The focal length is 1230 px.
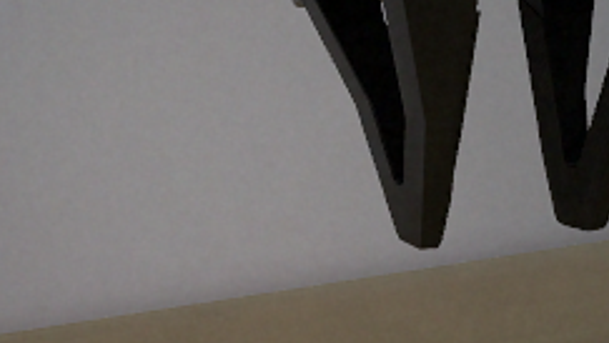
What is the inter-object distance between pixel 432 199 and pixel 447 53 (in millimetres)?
36

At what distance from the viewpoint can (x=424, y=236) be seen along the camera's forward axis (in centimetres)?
28.1

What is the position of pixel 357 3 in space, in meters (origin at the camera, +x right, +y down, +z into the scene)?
(0.012, -0.040, 0.293)

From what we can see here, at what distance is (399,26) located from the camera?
9.95 inches

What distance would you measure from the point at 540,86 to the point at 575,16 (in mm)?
20

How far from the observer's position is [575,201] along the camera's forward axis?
0.988 ft

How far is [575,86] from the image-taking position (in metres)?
0.308

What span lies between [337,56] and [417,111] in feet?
0.119

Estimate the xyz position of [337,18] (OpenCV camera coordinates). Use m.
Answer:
(0.008, -0.036, 0.291)

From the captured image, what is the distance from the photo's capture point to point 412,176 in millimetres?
277

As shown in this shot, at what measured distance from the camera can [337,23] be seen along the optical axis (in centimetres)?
29.0

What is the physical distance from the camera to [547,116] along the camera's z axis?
0.309 m

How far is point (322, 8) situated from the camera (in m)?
0.290

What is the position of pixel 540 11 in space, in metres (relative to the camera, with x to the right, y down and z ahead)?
(0.059, -0.040, 0.312)

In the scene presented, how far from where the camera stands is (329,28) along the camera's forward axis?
29.0 cm
